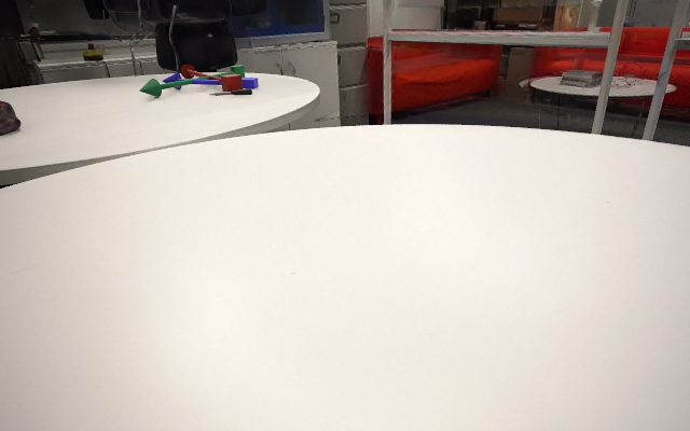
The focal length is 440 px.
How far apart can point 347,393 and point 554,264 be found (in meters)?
0.212

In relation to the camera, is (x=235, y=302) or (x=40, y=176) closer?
(x=235, y=302)

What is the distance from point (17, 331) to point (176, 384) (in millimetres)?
141

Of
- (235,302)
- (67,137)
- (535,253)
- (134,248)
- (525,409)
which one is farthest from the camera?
(67,137)

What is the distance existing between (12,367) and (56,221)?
24.4 centimetres

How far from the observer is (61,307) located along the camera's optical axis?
1.092 ft

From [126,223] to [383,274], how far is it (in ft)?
0.939

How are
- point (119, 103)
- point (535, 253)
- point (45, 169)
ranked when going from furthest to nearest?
1. point (119, 103)
2. point (45, 169)
3. point (535, 253)

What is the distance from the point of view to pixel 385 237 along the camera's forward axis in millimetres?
413

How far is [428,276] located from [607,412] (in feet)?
0.493

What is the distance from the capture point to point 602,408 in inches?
9.08

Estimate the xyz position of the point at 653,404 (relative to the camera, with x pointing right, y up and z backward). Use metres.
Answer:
(0.163, -0.100, -0.232)

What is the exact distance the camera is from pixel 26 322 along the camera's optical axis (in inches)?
12.51

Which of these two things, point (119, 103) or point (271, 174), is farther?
point (119, 103)

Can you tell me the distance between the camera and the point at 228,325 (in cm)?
30.5

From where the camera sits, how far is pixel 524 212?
44.9cm

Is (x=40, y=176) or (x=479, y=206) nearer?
(x=479, y=206)

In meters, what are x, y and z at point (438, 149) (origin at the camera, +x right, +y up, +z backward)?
(0.140, 0.099, -0.660)

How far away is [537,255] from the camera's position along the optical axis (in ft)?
1.219

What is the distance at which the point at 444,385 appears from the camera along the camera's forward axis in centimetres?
24.9

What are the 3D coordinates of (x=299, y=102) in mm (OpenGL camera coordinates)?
(-107, 263, -1028)

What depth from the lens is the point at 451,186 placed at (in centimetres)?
52.1

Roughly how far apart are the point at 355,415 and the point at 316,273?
144 millimetres
